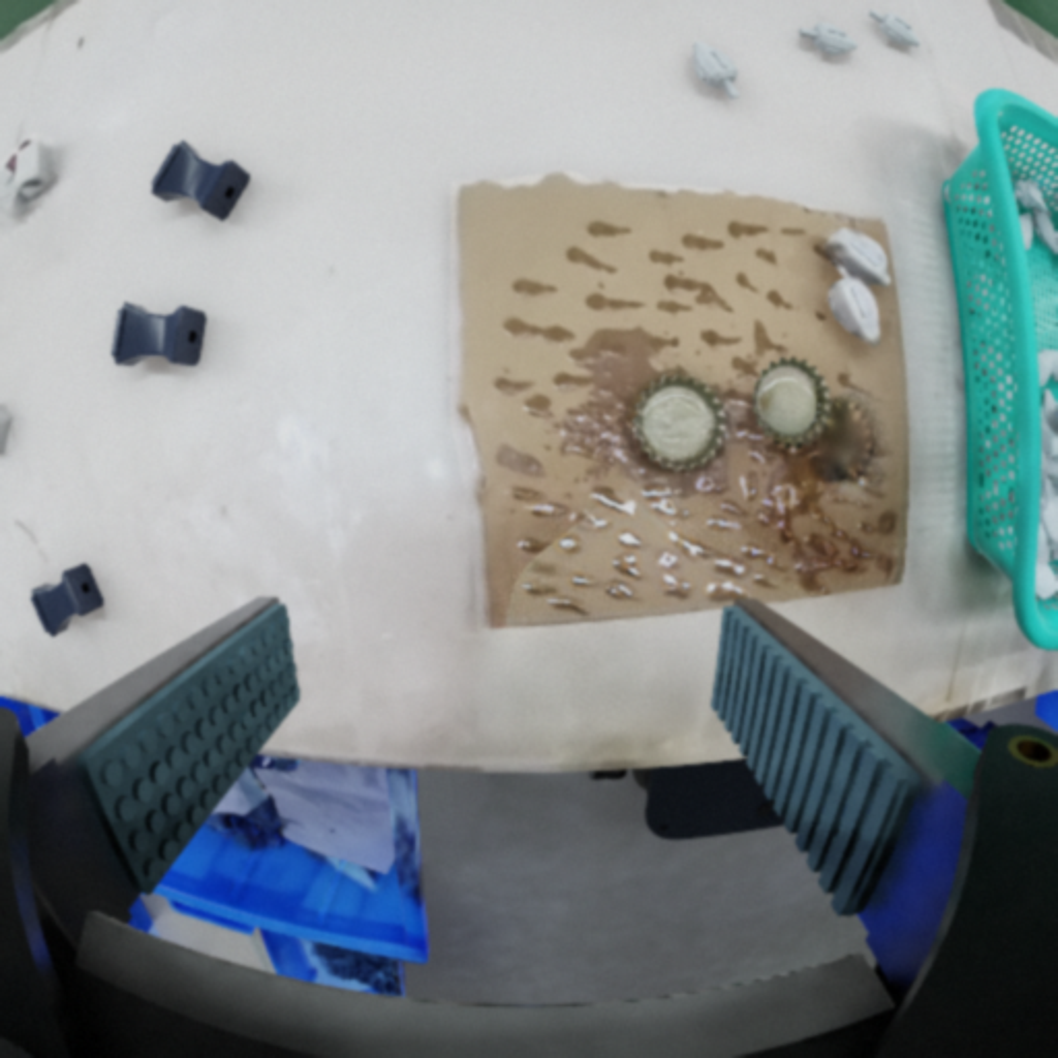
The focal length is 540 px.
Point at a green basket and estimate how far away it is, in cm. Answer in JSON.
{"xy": [1013, 300], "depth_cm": 11.5}
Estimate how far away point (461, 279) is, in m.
0.162
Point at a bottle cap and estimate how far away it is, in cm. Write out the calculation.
Pixel: (674, 412)
Edges: (648, 390), (714, 456)
Size in the image = √((714 − 648)² + (456 − 390)²) = 93 px
Actual size ≈ 3.0 cm
Depth = focal length × actual size / size in the image = 540 × 3.0 / 93 = 17.4 cm
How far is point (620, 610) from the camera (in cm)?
18.3
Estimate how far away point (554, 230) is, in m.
0.158
